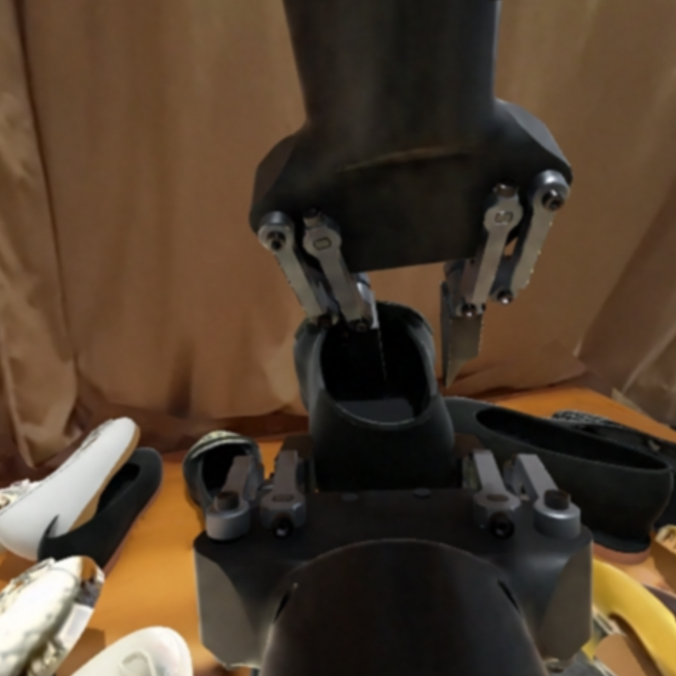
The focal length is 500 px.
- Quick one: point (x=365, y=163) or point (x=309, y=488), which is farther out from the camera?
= point (x=309, y=488)
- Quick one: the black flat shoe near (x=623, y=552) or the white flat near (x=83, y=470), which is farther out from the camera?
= white flat
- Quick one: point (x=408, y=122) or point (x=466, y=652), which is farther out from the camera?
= point (x=408, y=122)
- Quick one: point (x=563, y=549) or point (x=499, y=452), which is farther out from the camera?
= point (x=499, y=452)
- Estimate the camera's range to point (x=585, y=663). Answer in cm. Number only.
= 30.3
